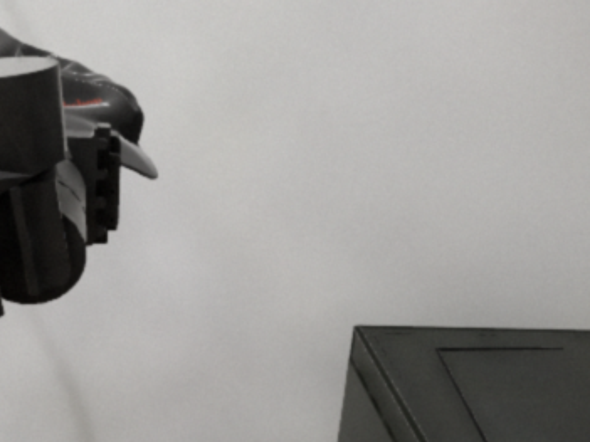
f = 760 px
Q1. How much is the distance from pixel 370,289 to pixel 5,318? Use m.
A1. 0.62

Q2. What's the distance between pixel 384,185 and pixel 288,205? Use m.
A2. 0.17

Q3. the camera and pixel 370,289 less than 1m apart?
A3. nope

